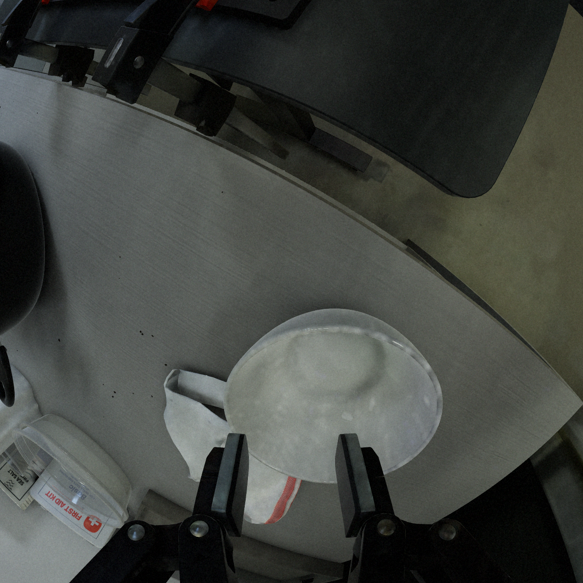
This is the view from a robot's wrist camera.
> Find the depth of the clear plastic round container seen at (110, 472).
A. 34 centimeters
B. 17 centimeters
A.
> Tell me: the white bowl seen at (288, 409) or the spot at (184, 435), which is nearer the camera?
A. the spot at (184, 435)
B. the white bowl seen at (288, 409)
B.
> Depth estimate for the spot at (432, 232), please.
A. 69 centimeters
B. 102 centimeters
B.
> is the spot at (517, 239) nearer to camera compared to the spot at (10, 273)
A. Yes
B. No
B.
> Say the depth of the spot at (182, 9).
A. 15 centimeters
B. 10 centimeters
B.
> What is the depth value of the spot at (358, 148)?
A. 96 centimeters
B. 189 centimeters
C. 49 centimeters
A.
